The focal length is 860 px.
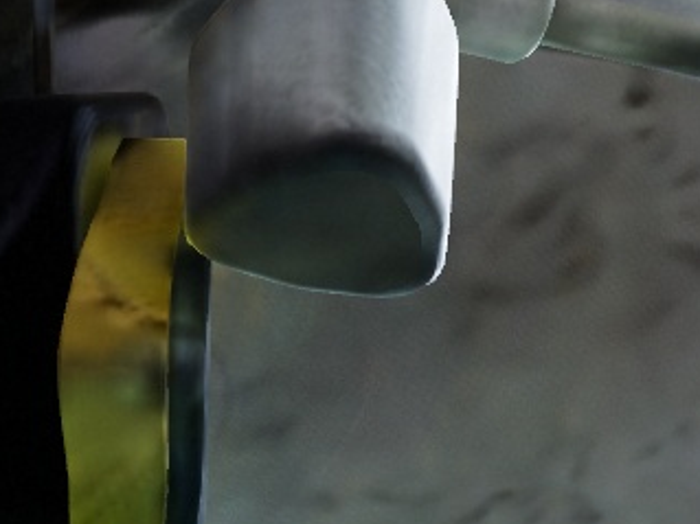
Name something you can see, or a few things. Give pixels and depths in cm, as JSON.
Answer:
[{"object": "white pipe fitting", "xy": [330, 47], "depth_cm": 10.9}]

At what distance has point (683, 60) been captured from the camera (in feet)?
0.504

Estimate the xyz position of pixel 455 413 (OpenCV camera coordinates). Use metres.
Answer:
(0.036, 0.050, 0.286)

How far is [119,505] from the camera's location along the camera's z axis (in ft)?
0.415

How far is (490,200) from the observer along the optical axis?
0.863 feet

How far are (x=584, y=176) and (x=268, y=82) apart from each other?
16.9 centimetres

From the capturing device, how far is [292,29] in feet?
0.374

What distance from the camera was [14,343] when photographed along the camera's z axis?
145 mm

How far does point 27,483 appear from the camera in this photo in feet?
0.494

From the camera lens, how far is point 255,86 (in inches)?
4.47

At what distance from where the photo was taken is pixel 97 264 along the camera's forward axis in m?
0.132

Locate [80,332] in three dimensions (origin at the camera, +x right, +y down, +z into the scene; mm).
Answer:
(-38, 10, 117)
